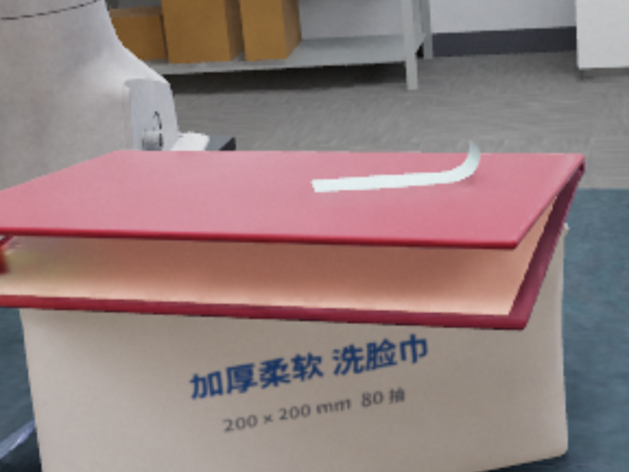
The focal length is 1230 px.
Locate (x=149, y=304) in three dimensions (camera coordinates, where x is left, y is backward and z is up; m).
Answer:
(0.055, -0.418, -0.023)

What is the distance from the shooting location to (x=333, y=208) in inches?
16.82

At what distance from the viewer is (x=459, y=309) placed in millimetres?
389

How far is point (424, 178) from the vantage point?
0.468m

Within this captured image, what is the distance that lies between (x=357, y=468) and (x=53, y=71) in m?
0.396

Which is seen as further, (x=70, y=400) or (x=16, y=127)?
(x=16, y=127)

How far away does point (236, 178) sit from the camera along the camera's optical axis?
49.6cm

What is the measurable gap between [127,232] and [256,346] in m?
0.075

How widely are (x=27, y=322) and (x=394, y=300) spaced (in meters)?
0.133

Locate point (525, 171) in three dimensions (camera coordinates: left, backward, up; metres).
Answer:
(-0.082, -0.477, 0.025)

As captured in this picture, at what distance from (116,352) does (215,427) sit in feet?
0.157

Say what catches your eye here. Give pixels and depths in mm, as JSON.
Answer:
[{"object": "red book", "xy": [503, 239], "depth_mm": 370}, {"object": "white curled strip", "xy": [322, 184], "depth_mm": 465}]

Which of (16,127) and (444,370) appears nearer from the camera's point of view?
(444,370)

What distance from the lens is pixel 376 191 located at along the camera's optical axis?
1.489 feet

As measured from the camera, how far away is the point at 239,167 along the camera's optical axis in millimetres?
521

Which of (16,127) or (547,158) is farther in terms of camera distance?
(16,127)

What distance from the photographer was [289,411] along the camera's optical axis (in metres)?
0.469

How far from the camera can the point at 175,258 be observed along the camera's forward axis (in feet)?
1.492
